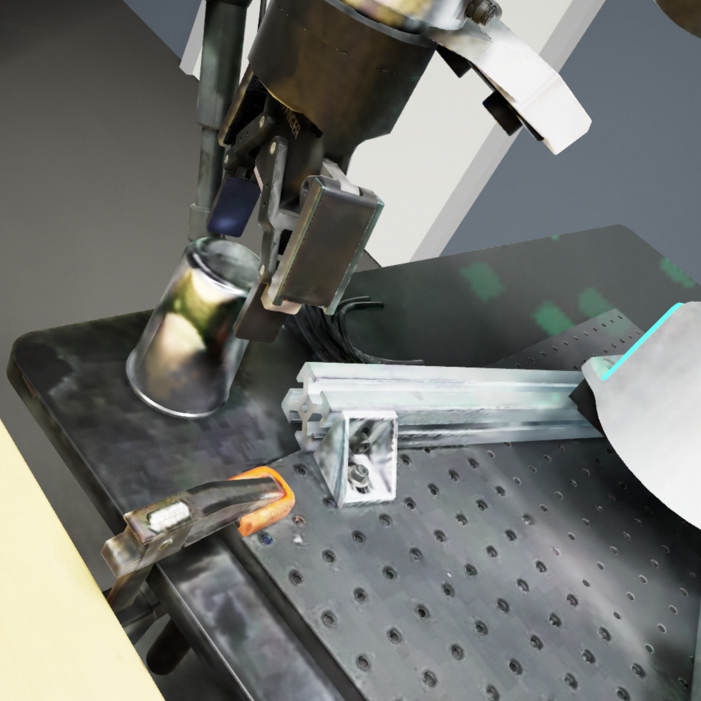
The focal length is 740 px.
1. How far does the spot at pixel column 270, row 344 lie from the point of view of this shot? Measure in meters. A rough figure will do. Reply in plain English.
The distance between the lens and the spot at pixel column 270, row 344 is 0.52m.
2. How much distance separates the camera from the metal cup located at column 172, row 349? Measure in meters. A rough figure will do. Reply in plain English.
Seen from the camera, the metal cup located at column 172, row 349 lies at a depth of 0.40m.
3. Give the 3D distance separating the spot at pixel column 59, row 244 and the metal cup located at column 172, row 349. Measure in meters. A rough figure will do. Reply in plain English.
Straight-line distance, the spot at pixel column 59, row 244 to the metal cup located at column 172, row 349: 1.40m.
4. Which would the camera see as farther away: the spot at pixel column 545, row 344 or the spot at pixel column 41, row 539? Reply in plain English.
Seen from the camera, of the spot at pixel column 545, row 344 and the spot at pixel column 41, row 539 the further one is the spot at pixel column 545, row 344.
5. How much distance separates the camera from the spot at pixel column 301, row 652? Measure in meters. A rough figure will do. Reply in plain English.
The picture puts the spot at pixel column 301, row 652 at a depth of 0.35m.
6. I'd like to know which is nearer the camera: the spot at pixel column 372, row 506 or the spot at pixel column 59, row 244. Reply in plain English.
When the spot at pixel column 372, row 506 and the spot at pixel column 59, row 244 are compared by distance to the camera, the closer is the spot at pixel column 372, row 506.
